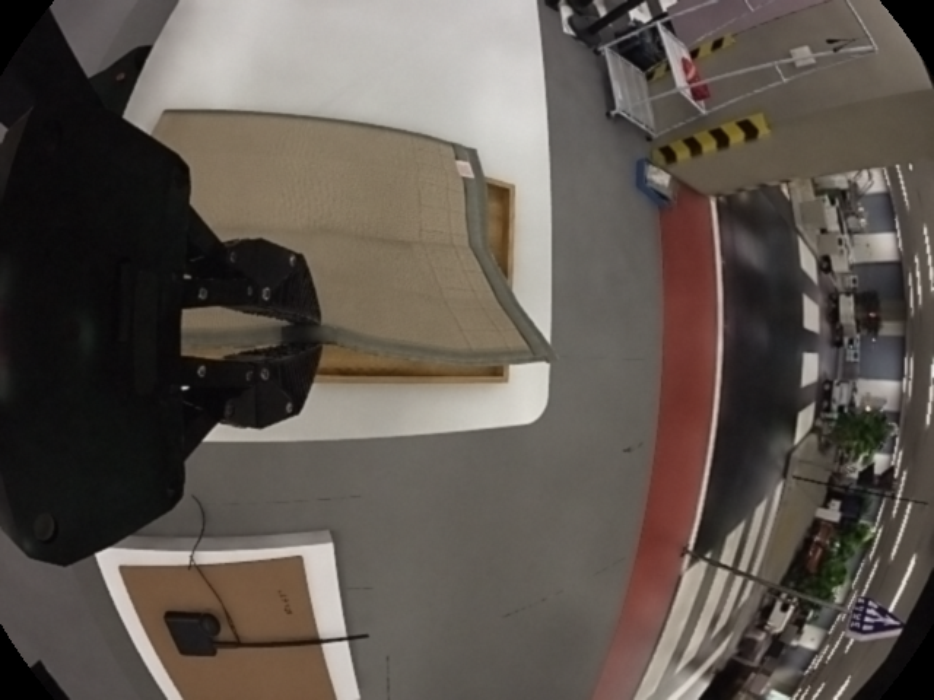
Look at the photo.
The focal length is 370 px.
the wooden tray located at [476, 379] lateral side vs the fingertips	Right
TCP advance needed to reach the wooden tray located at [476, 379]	25 centimetres
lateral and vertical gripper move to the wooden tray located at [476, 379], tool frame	Right by 9 centimetres; down by 5 centimetres
